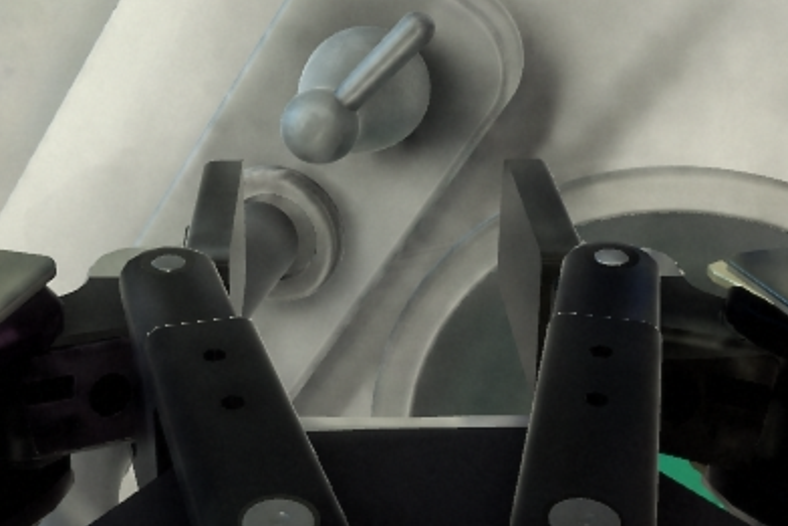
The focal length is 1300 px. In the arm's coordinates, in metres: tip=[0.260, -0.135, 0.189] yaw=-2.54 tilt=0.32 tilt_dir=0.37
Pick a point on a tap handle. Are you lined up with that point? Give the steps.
Tap handle: pixel (387, 71)
Going straight down, the gripper lands at: (490, 79)
Gap right in the image ≈ -0.012 m
Gap up in the image ≈ 0.011 m
Image right, in the arm's axes = (cos(yaw), sin(yaw)) = (cos(-2.54), sin(-2.54)) = (-0.824, -0.566)
Image up, in the arm's axes = (-sin(yaw), cos(yaw)) = (0.566, -0.824)
Move = gap right × image right + gap up × image up = -0.012 × (-0.824, -0.566) + 0.011 × (0.566, -0.824) = (0.016, -0.002) m
New position = tip + move = (0.260, -0.135) + (0.016, -0.002) = (0.276, -0.137) m
Distance to move = √(0.016² + (-0.002)²) = 0.016 m
Lined up (within 0.02 m)? 0.016 < 0.02, so yes
